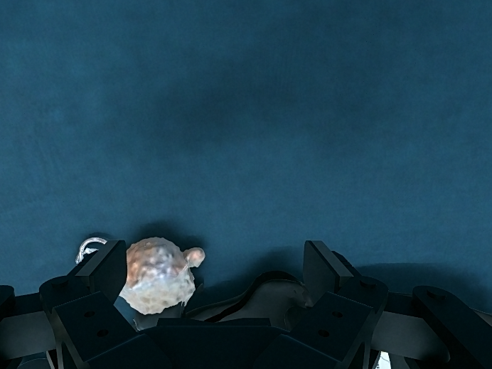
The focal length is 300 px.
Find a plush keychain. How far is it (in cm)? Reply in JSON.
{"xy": [151, 268], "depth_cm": 21.3}
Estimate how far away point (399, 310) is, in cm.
9.3
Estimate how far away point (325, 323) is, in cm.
7.1
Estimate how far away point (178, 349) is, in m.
0.071
